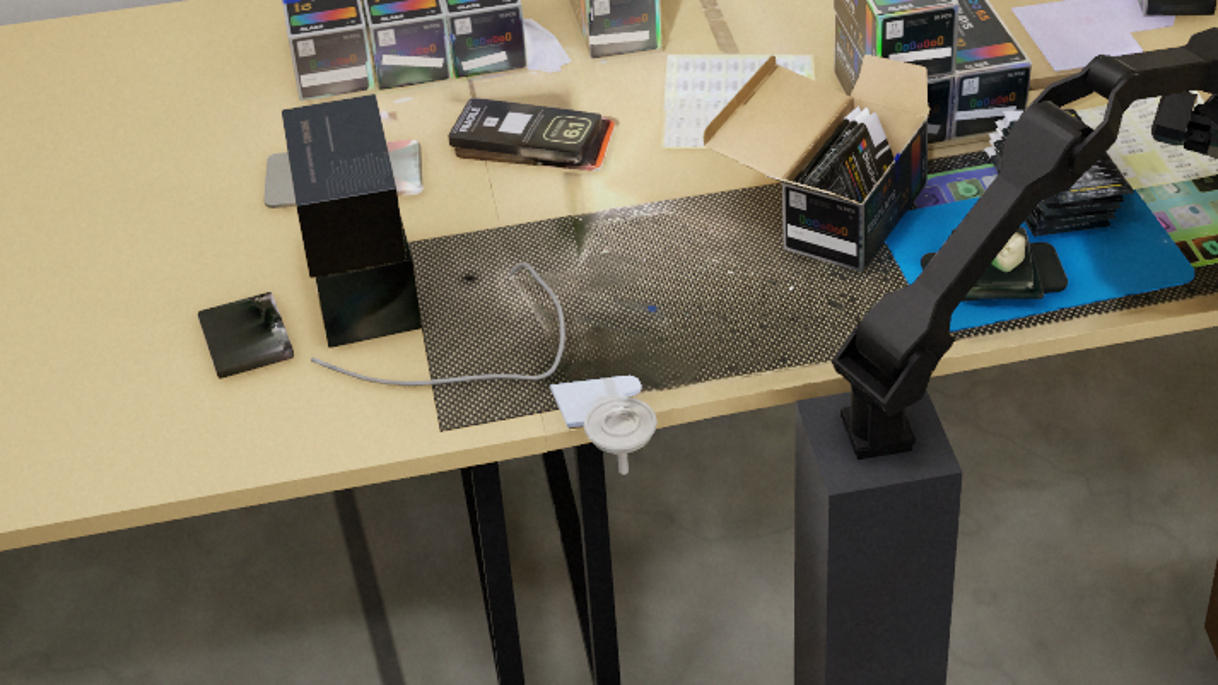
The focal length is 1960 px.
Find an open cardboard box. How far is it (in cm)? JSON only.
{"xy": [776, 101], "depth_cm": 232.5}
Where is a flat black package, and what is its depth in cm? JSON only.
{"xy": [581, 127], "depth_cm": 244.0}
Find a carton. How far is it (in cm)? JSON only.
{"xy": [404, 60], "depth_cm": 253.7}
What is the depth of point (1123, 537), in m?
2.92
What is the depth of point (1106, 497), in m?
2.98
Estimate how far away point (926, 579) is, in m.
2.08
